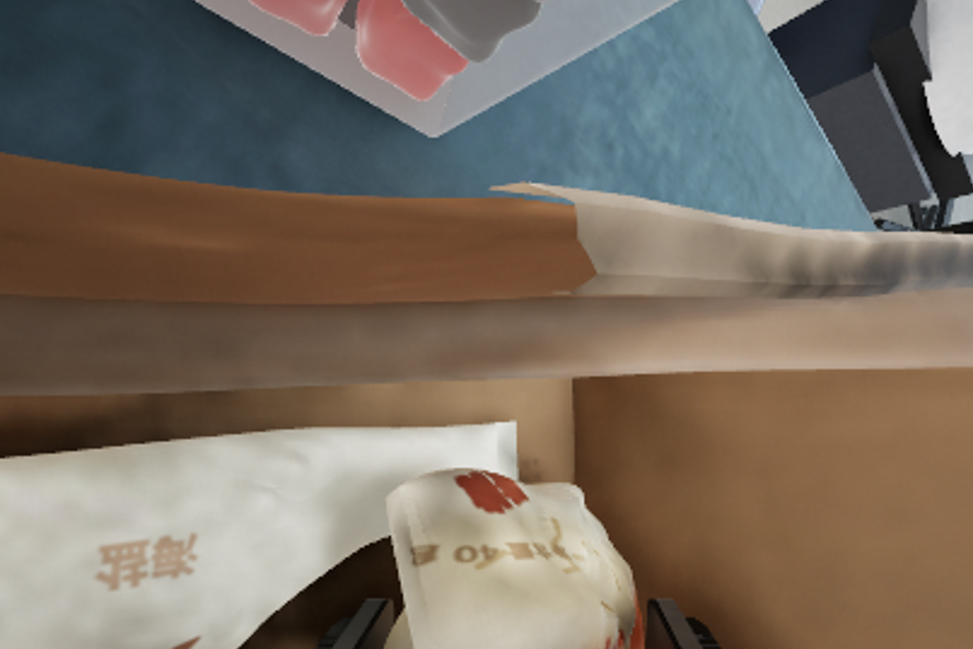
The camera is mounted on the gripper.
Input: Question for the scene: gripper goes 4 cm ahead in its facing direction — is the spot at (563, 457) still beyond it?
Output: yep
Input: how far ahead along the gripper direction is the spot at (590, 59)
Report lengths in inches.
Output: Looks like 3.3 in.
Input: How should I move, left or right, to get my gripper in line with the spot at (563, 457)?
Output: I'd say right.
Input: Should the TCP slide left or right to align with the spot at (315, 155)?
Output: Pretty sure it's left.
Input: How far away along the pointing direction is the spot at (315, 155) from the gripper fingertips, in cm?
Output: 1.3 cm or so.
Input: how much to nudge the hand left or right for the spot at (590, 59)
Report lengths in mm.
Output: Approximately 28 mm right.
